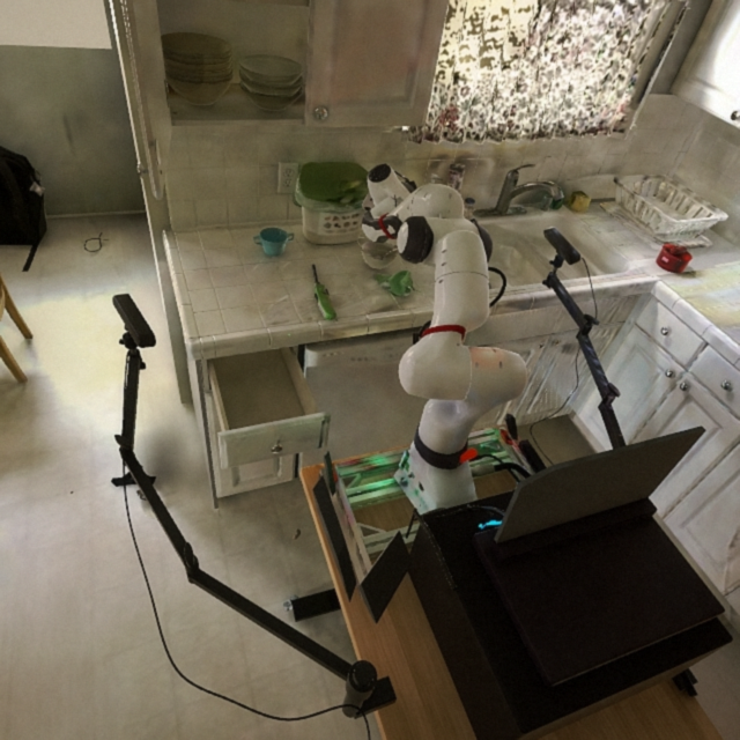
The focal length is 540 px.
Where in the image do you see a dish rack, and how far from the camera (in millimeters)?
(685, 230), 2289 millimeters

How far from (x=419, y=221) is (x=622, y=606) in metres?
0.829

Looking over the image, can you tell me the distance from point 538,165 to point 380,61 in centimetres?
108.3

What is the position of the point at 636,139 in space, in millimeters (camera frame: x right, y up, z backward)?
(1184, 1025, -2383)

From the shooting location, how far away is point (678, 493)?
2176mm

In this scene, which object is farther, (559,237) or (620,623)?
(559,237)

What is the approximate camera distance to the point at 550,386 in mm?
2384

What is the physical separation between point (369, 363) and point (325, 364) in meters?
0.160

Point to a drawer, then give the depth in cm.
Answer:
(272, 397), 165.3 cm

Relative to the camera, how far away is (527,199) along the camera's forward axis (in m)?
2.400

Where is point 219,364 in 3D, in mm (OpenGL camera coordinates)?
(-484, 17, -1721)

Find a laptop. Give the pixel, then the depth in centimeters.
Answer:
(561, 561), 95.8 centimeters

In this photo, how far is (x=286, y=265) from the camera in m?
1.846

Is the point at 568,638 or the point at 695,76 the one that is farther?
the point at 695,76

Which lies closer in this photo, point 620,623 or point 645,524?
point 620,623

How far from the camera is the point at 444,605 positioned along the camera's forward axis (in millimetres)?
991

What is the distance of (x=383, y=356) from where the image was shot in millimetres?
1815

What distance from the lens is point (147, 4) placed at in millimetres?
1063

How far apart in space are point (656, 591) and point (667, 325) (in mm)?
1445

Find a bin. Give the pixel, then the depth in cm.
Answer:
[343, 192], 183.8 cm

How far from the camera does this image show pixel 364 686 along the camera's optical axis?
2.701 feet
